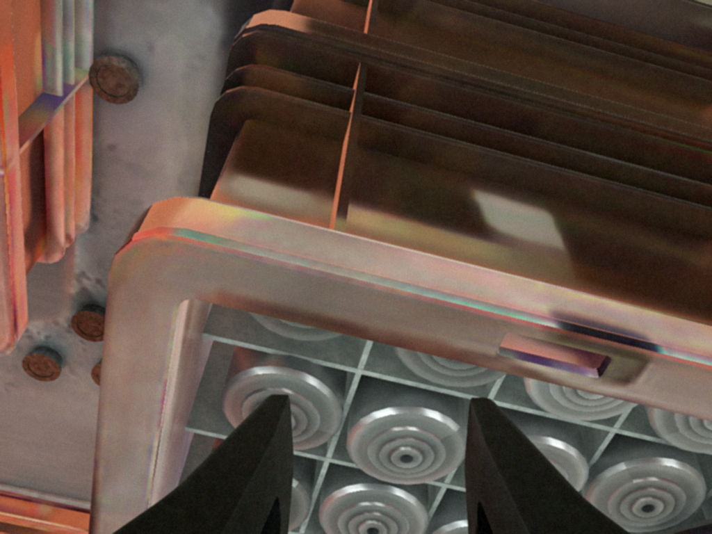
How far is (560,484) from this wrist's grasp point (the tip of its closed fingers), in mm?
39

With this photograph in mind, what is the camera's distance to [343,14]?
0.292m

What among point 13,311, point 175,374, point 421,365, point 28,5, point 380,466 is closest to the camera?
point 175,374

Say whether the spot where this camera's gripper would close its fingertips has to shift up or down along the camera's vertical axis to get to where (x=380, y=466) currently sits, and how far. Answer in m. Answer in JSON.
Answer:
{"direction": "down", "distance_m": 0.037}

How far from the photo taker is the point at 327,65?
23.7 centimetres

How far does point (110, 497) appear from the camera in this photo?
0.189 metres

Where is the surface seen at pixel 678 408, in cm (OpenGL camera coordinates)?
(6.7, -2.9, -15.9)

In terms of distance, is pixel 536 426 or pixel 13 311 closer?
pixel 536 426

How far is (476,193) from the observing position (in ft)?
0.686

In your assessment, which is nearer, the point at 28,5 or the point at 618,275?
the point at 618,275

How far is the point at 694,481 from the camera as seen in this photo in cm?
23.3

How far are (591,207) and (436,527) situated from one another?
11.8 cm

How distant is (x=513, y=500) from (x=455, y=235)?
0.116 meters

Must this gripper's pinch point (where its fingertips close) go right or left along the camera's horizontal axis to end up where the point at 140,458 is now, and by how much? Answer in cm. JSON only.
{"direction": "left", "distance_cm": 5.4}

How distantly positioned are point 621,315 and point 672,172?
112 millimetres

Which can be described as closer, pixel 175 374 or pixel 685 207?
pixel 175 374

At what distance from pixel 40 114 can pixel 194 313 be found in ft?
0.604

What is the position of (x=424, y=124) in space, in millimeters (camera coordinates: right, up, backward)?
(20, 42, -224)

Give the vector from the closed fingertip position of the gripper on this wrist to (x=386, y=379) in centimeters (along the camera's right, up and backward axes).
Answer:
(0.6, -0.9, -11.0)

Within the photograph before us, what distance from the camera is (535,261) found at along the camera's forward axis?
0.189 metres

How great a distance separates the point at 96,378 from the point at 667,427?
0.362 meters

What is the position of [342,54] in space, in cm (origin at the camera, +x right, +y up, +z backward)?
(-0.4, 6.5, -23.5)

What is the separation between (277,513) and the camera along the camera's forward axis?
0.337ft

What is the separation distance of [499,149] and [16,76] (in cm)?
20.1

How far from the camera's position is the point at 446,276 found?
6.06 inches

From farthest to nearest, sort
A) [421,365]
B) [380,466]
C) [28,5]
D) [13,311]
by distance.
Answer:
[13,311], [28,5], [380,466], [421,365]

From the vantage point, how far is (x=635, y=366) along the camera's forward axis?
153mm
